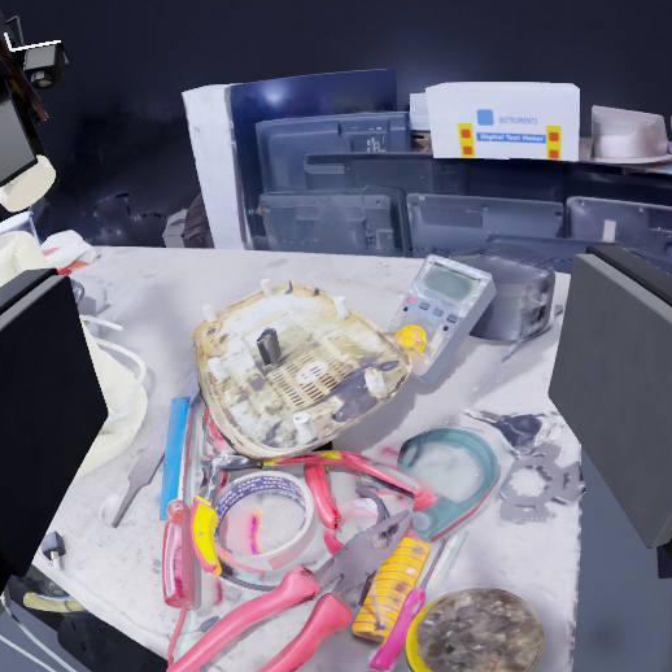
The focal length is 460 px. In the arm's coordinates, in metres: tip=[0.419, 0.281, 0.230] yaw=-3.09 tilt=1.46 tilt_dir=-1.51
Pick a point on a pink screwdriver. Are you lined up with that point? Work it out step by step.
Pink screwdriver: pixel (418, 597)
Where the gripper would land if it went straight down: below the image
Gap right in the image ~ 0.024 m
Gap up in the image ~ 0.079 m
Image right, in the arm's axes = (cos(yaw), sin(yaw)) = (cos(-3.09), sin(-3.09)) = (-0.999, -0.052)
Image up, in the arm's axes = (-sin(yaw), cos(yaw)) = (0.052, -0.999)
Move = gap right * image right + gap up * image up = 0.024 * (-0.999, -0.052) + 0.079 * (0.052, -0.999) = (-0.020, -0.080) m
Goal = tip + move = (0.419, 0.281) + (-0.020, -0.080) = (0.399, 0.201) m
Distance to move = sqrt((-0.020)**2 + (-0.080)**2) = 0.082 m
Lined up (within 0.02 m)? 0.082 >= 0.02, so no
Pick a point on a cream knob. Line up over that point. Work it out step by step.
Cream knob: pixel (38, 184)
Where the gripper would land if it went straight down: below the image
Gap right in the image ~ -0.173 m
Gap up in the image ~ 0.184 m
Image right, in the arm's axes = (cos(yaw), sin(yaw)) = (cos(-3.09), sin(-3.09)) = (-0.999, -0.052)
Image up, in the arm's axes = (-sin(yaw), cos(yaw)) = (0.052, -0.999)
Move = gap right * image right + gap up * image up = -0.173 * (-0.999, -0.052) + 0.184 * (0.052, -0.999) = (0.182, -0.175) m
Goal = tip + move = (0.419, 0.281) + (0.182, -0.175) = (0.601, 0.106) m
Distance to move = sqrt(0.182**2 + (-0.175)**2) = 0.252 m
Lined up already (within 0.02 m)? 0.252 >= 0.02, so no
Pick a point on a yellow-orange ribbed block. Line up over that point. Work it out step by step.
Yellow-orange ribbed block: pixel (405, 579)
Where the gripper would land if it went straight down: below the image
Gap right in the image ~ 0.016 m
Gap up in the image ~ 0.098 m
Image right, in the arm's axes = (cos(yaw), sin(yaw)) = (cos(-3.09), sin(-3.09)) = (-0.999, -0.052)
Image up, in the arm's axes = (-sin(yaw), cos(yaw)) = (0.052, -0.999)
Move = gap right * image right + gap up * image up = 0.016 * (-0.999, -0.052) + 0.098 * (0.052, -0.999) = (-0.011, -0.099) m
Goal = tip + move = (0.419, 0.281) + (-0.011, -0.099) = (0.408, 0.182) m
Distance to move = sqrt((-0.011)**2 + (-0.099)**2) = 0.100 m
Lined up already (within 0.02 m)? 0.100 >= 0.02, so no
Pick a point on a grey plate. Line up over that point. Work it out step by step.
Grey plate: pixel (516, 505)
Where the gripper would land if it went straight down: below the image
Gap right in the image ~ 0.124 m
Gap up in the image ~ 0.153 m
Image right, in the arm's axes = (cos(yaw), sin(yaw)) = (cos(-3.09), sin(-3.09)) = (-0.999, -0.052)
Image up, in the arm's axes = (-sin(yaw), cos(yaw)) = (0.052, -0.999)
Move = gap right * image right + gap up * image up = 0.124 * (-0.999, -0.052) + 0.153 * (0.052, -0.999) = (-0.116, -0.159) m
Goal = tip + move = (0.419, 0.281) + (-0.116, -0.159) = (0.303, 0.122) m
Distance to move = sqrt((-0.116)**2 + (-0.159)**2) = 0.197 m
Lined up already (within 0.02 m)? 0.197 >= 0.02, so no
